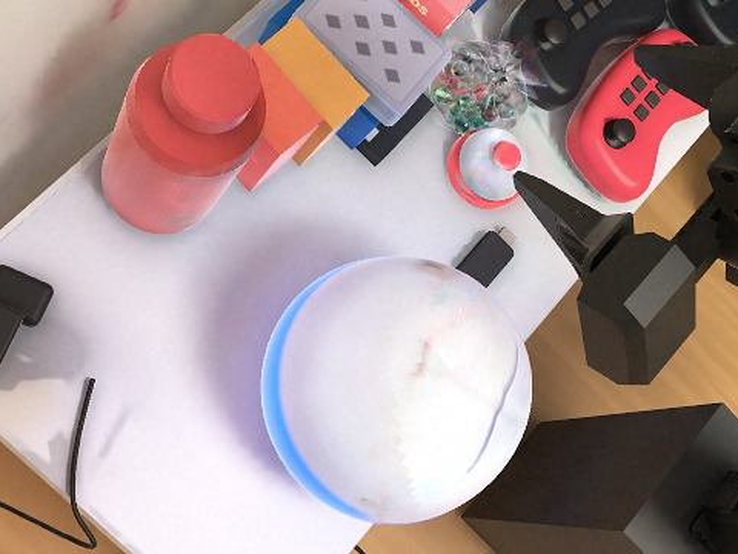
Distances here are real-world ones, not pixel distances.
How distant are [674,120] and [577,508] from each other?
1.118ft

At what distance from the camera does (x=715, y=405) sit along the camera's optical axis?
3.006 feet

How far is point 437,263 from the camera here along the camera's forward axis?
2.380 feet

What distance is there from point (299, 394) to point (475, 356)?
0.360 ft

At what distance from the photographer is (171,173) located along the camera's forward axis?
0.65 meters

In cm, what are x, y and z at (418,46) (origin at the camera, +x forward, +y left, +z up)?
(78.5, -3.5, 16.1)

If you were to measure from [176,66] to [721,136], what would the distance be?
12.09 inches

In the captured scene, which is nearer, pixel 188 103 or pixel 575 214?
pixel 575 214

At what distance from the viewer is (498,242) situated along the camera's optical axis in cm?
86.1

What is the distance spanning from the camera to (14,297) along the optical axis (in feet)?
2.40

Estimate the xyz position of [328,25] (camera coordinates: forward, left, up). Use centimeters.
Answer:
(76.7, 2.8, 17.1)

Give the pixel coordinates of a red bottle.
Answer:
(162, 159)

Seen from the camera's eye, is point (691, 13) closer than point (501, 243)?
No

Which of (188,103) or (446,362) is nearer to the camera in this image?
(188,103)

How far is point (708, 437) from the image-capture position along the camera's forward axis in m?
0.90

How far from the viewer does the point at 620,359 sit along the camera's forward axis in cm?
44.0

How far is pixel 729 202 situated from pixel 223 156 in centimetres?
32.1

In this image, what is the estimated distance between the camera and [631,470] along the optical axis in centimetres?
94.6
